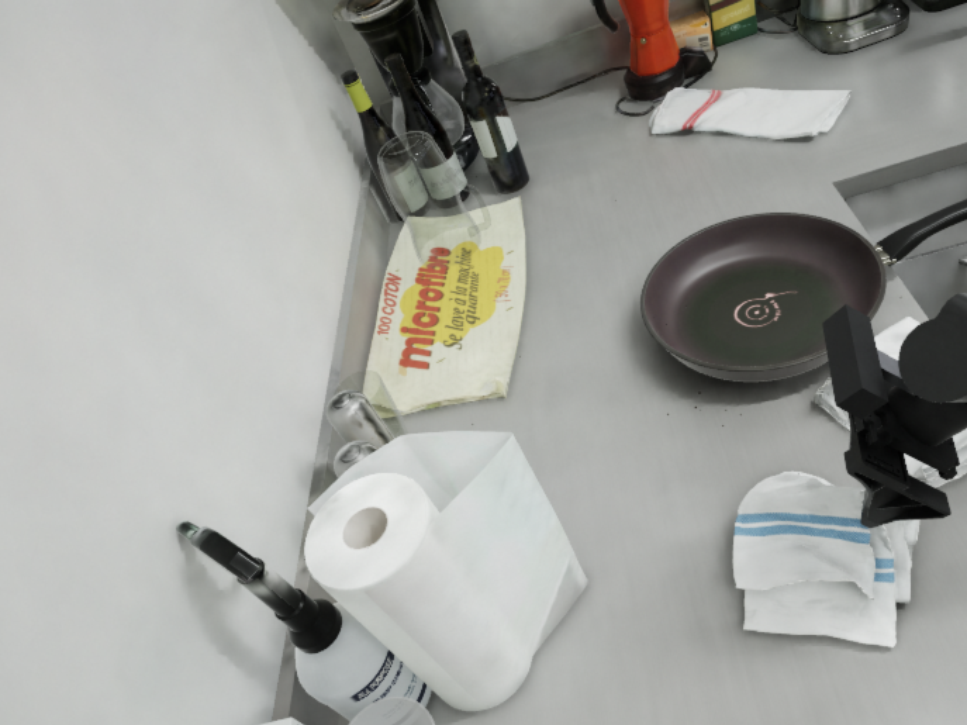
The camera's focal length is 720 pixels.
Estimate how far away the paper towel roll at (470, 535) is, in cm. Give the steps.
Actual size ≈ 19.9 cm
Opposite edges: (376, 637), (531, 471)
Apparent size = √((531 − 376)² + (637 − 471)²) = 227 px
Depth = focal length × actual size ÷ apparent size = 720 × 19.9 ÷ 227 = 63.1 cm
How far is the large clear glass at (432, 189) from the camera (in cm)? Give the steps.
Actual size ≈ 23.6 cm
Opposite edges: (405, 132), (465, 259)
Apparent size = √((465 − 405)² + (259 − 132)²) = 140 px
Depth = focal length × actual size ÷ apparent size = 720 × 23.6 ÷ 140 = 121.4 cm
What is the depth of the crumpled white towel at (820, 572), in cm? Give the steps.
Actual size ≈ 14.7 cm
Opposite edges: (813, 634), (831, 484)
Apparent size = √((831 − 813)² + (634 − 484)²) = 151 px
Depth = focal length × actual size ÷ apparent size = 720 × 14.7 ÷ 151 = 70.1 cm
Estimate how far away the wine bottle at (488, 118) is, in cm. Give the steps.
Actual size ≈ 30.2 cm
Opposite edges: (460, 31), (513, 192)
Apparent size = √((513 − 460)² + (192 − 31)²) = 169 px
Depth = focal length × actual size ÷ apparent size = 720 × 30.2 ÷ 169 = 128.7 cm
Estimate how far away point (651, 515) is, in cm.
85.0
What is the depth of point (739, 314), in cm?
100.9
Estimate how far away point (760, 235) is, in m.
1.07
